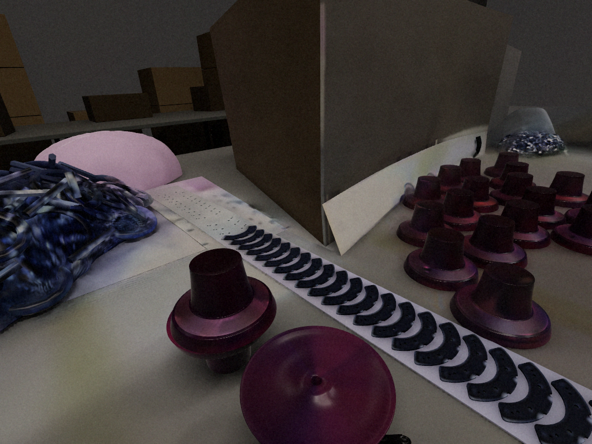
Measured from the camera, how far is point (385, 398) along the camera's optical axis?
149mm

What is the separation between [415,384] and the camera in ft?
0.73

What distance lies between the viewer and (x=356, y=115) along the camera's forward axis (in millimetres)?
386

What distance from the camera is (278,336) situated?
7.38 inches

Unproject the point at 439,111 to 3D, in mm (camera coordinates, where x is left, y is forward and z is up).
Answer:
(-293, 619, 225)

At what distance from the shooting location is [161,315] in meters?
0.30

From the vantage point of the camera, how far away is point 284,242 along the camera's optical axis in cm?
42.6

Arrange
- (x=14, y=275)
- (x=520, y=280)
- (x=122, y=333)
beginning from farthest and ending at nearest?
(x=14, y=275)
(x=122, y=333)
(x=520, y=280)

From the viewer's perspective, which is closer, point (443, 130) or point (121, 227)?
point (121, 227)

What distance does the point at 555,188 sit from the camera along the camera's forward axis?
20.18 inches

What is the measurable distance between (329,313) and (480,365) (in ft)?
0.41

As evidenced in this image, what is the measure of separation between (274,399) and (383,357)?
12.5 centimetres

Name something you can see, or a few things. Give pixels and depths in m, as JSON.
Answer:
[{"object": "white backing strip", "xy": [200, 213], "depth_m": 0.535}]

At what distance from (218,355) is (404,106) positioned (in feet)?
1.53

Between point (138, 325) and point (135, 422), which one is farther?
point (138, 325)

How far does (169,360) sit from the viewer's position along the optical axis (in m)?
0.25

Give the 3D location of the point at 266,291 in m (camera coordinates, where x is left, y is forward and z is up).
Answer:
(0.023, 0.237, -0.054)

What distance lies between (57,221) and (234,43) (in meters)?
0.41
